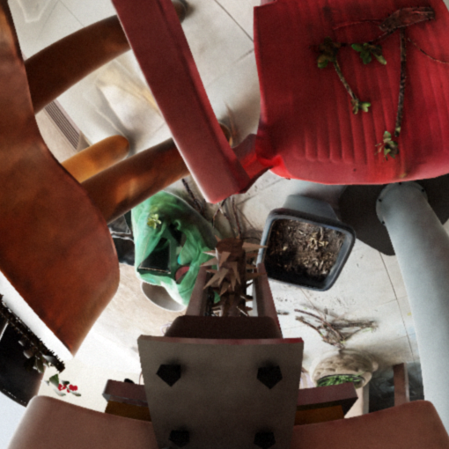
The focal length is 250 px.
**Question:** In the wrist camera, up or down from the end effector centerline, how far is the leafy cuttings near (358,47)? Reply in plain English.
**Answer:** It's 9.5 inches up.

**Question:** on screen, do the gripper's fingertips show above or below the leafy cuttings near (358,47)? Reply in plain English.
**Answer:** In the shot, the gripper's fingertips are below the leafy cuttings near (358,47).

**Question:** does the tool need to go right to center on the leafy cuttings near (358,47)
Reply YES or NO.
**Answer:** YES.

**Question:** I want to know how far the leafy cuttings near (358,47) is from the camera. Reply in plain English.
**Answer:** The leafy cuttings near (358,47) sits about 11.5 inches away.

